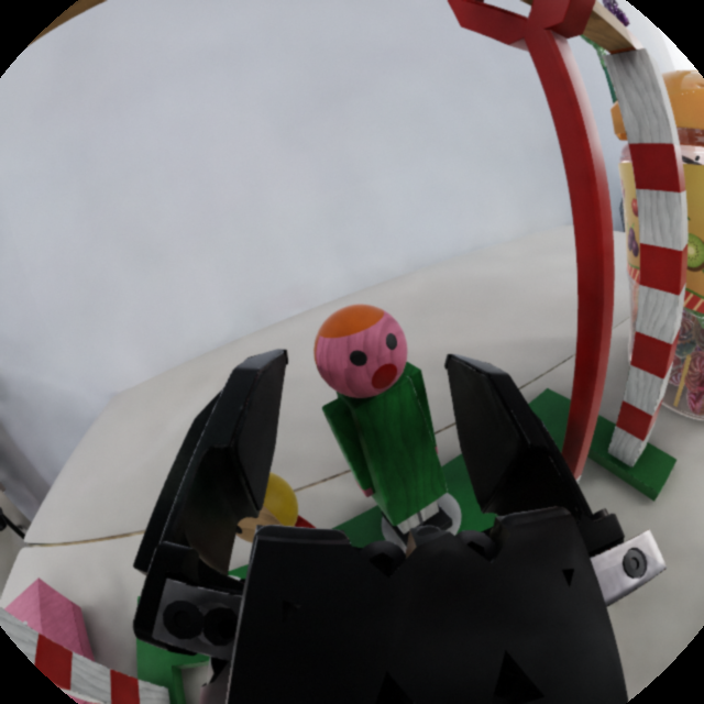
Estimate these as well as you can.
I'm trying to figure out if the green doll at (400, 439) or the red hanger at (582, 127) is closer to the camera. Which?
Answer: the red hanger
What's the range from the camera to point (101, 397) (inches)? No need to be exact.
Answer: 21 in
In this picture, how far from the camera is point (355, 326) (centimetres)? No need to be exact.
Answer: 9 cm
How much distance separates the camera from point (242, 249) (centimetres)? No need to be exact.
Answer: 51 cm
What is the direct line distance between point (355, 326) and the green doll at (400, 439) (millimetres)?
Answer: 46 mm
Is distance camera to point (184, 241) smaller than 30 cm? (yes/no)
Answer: no
